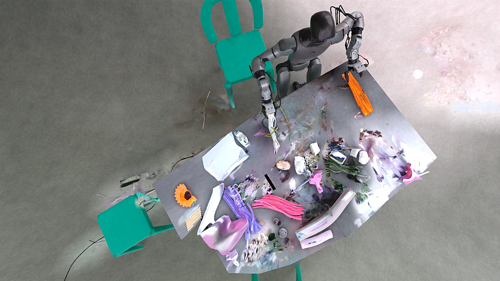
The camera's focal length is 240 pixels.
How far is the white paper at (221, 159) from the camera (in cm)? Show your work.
Physical span ≈ 24.8 cm
Edge pixels: (208, 172), (238, 145)
Apparent span = sqrt((238 - 208)^2 + (172 - 145)^2) = 40 px
Distance = focal length * physical span / apparent span = 240 * 24.8 / 40 = 148.8 cm
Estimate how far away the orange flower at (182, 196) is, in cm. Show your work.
Physical span ≈ 13.7 cm
Edge pixels: (176, 188), (190, 205)
Apparent span = sqrt((190 - 176)^2 + (205 - 188)^2) = 22 px
Distance = focal length * physical span / apparent span = 240 * 13.7 / 22 = 149.5 cm
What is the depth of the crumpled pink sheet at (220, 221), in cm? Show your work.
Physical span ≈ 26.2 cm
Edge pixels: (203, 215), (245, 230)
Apparent span = sqrt((245 - 203)^2 + (230 - 215)^2) = 45 px
Distance = focal length * physical span / apparent span = 240 * 26.2 / 45 = 139.7 cm
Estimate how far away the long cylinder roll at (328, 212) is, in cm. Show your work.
Physical span ≈ 41.9 cm
Edge pixels: (299, 240), (353, 190)
Apparent span = sqrt((353 - 299)^2 + (240 - 190)^2) = 74 px
Distance = focal length * physical span / apparent span = 240 * 41.9 / 74 = 135.9 cm
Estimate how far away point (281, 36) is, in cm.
248.4
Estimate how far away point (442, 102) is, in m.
2.227
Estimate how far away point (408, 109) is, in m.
2.236
